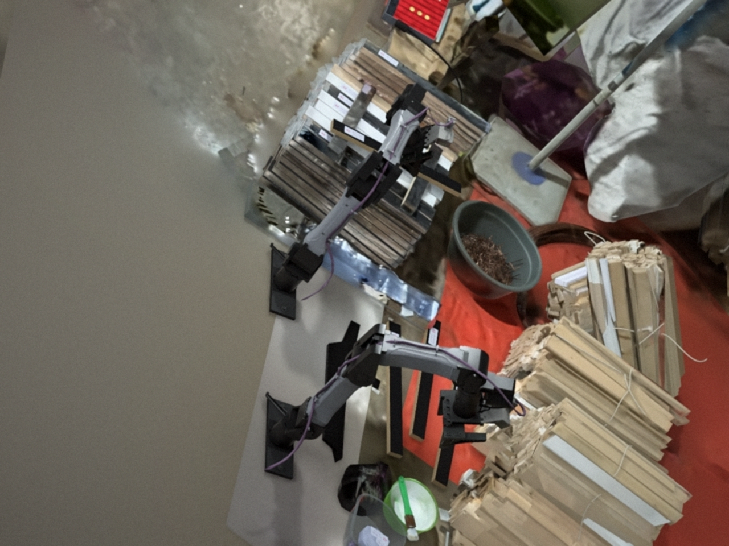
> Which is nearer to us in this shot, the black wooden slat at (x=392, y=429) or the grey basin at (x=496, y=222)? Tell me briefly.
It's the black wooden slat.
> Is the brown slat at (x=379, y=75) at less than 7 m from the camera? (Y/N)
Y.
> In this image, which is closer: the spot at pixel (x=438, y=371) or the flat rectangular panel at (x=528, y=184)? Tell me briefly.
The spot at pixel (x=438, y=371) is nearer.
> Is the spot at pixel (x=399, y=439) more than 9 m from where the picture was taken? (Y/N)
N.
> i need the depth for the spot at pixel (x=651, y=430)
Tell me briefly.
3.97 m, roughly.
